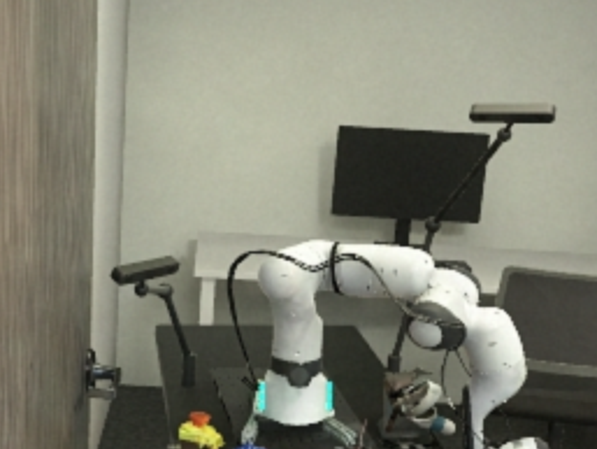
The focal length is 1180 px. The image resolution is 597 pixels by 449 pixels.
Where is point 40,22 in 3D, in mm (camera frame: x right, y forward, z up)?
(-402, 1858, 314)

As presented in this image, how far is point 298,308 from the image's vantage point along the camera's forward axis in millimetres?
2535

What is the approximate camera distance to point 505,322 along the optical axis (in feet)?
7.89

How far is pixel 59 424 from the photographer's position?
2.19 metres

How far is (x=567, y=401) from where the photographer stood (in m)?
3.38

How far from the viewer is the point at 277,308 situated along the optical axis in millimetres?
2547

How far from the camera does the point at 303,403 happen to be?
2.60 m

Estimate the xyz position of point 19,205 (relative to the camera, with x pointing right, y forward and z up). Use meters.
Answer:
(-0.418, 1.762, 0.028)

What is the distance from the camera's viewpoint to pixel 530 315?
3358 mm

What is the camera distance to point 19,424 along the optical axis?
182.8 centimetres

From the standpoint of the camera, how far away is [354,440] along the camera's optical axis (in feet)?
8.54

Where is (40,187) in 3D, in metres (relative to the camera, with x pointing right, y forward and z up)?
(-0.419, 1.913, 0.061)
